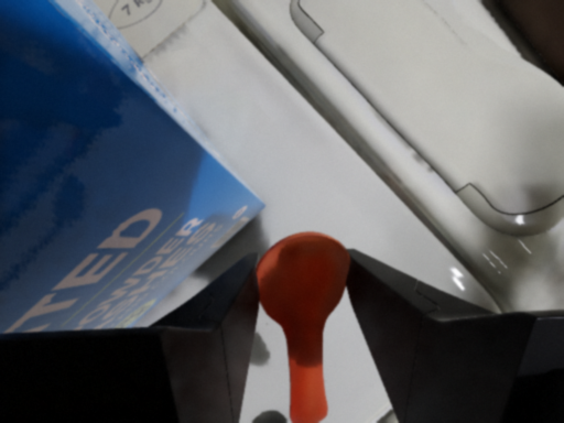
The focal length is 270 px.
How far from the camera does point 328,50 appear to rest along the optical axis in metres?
0.279

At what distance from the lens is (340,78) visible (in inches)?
10.97

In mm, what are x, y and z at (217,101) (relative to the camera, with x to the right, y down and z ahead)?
(-69, -117, 293)

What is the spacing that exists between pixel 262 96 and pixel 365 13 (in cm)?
13.3

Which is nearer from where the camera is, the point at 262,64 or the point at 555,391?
the point at 555,391

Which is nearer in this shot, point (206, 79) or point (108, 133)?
point (108, 133)

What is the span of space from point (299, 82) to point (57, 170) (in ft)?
0.959

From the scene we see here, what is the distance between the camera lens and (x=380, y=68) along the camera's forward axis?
26.9 cm

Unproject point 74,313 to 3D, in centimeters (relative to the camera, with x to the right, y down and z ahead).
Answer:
(-10.0, 4.9, 13.2)

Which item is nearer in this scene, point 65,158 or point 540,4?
point 65,158

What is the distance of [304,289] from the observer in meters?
0.115

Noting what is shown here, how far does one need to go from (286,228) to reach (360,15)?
9.04 inches

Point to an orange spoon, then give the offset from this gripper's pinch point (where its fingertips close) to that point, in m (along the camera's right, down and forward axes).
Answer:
[314, 268], offset (0.007, 0.002, -0.002)

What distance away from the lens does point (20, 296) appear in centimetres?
9.1

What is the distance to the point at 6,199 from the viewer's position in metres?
0.062

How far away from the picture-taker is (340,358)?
24.7 centimetres

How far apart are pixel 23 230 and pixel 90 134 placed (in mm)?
33

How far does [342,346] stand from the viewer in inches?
9.77
